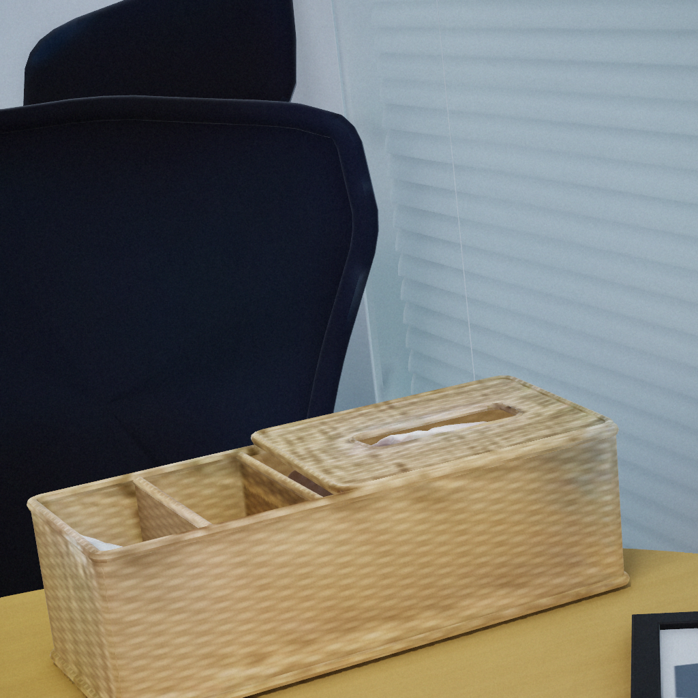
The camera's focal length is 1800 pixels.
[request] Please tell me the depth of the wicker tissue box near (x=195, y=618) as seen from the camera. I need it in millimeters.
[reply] 886
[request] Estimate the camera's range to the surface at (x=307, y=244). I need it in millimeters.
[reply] 1611
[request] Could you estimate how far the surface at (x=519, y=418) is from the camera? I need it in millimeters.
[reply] 1008
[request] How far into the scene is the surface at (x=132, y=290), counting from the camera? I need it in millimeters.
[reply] 1680
